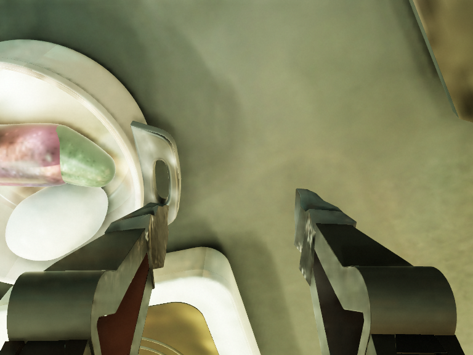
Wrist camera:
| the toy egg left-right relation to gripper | Left |
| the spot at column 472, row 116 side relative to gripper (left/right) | Right |
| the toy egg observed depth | 25.3 centimeters |
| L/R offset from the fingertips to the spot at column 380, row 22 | 6.9 centimeters to the right |
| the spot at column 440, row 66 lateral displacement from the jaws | 8.9 centimeters to the right |
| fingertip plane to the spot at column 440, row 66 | 5.7 centimeters |
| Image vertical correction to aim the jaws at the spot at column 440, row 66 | Up |
